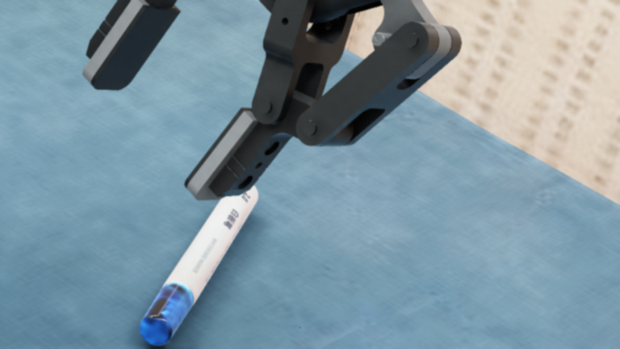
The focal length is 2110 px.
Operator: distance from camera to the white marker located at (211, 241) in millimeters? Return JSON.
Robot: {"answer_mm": 926}
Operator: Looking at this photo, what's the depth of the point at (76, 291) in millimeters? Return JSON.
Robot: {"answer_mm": 890}
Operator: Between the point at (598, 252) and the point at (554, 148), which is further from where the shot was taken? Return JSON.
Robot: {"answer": "point at (554, 148)"}
